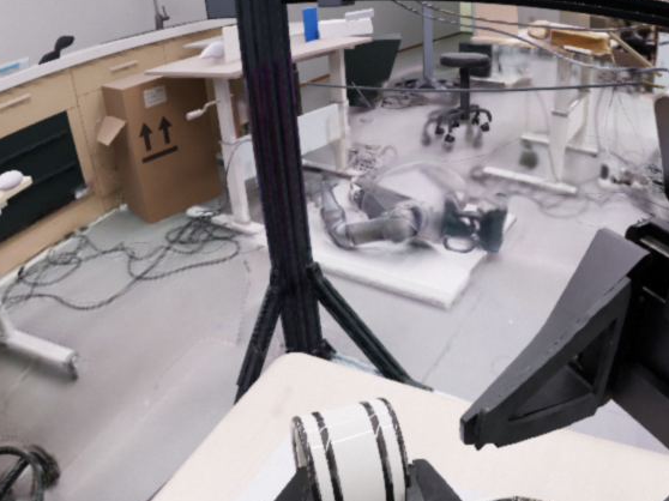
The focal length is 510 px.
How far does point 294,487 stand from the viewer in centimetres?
7.8

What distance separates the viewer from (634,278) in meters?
0.141

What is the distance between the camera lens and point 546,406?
0.147 meters

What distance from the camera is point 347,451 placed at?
7.3 centimetres

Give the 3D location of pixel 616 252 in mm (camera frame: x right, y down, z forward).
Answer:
(88, -1, 144)

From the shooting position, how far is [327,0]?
888mm

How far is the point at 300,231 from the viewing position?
126.8 centimetres

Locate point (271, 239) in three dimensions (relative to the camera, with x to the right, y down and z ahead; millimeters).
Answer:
(-158, -29, 1281)

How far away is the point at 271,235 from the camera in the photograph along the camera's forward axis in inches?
50.16

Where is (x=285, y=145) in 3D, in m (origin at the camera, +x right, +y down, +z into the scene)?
(-0.111, -0.238, 1.145)

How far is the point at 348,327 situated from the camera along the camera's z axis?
1301 mm

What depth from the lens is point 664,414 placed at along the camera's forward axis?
0.483 feet
